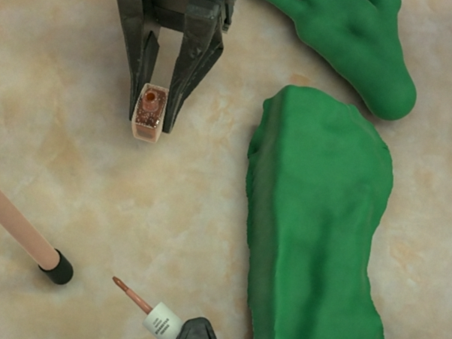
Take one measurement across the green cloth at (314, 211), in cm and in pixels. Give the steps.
Physical span ≈ 9.9 cm
Opposite edges: (248, 211), (384, 211)
Apparent span = 384 − 248 = 136 px
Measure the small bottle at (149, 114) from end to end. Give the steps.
Physical span ≈ 4.3 cm
Opposite edges: (143, 139), (156, 85)
Apparent span = √((156 − 143)² + (139 − 85)²) = 56 px
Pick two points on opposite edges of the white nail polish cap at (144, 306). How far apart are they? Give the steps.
Physical span ≈ 4.5 cm
Opposite edges: (112, 277), (176, 336)
Apparent span = √((176 − 112)² + (336 − 277)²) = 87 px
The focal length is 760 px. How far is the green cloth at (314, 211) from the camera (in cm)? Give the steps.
Distance from the camera = focal length × physical span ÷ apparent span = 760 × 9.9 ÷ 136 = 55.3 cm
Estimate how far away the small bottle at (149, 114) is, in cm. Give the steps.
Distance from the camera = focal length × physical span ÷ apparent span = 760 × 4.3 ÷ 56 = 58.4 cm
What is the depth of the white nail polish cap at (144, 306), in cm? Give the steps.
Distance from the camera = focal length × physical span ÷ apparent span = 760 × 4.5 ÷ 87 = 39.3 cm
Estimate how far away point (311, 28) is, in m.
0.625
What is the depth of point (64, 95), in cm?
63.6
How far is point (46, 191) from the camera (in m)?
0.597
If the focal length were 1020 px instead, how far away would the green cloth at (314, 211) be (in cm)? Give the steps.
Distance from the camera = focal length × physical span ÷ apparent span = 1020 × 9.9 ÷ 136 = 74.2 cm
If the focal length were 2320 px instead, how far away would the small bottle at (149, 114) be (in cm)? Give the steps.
Distance from the camera = focal length × physical span ÷ apparent span = 2320 × 4.3 ÷ 56 = 178.1 cm
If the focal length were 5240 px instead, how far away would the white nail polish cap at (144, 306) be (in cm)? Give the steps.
Distance from the camera = focal length × physical span ÷ apparent span = 5240 × 4.5 ÷ 87 = 271.0 cm
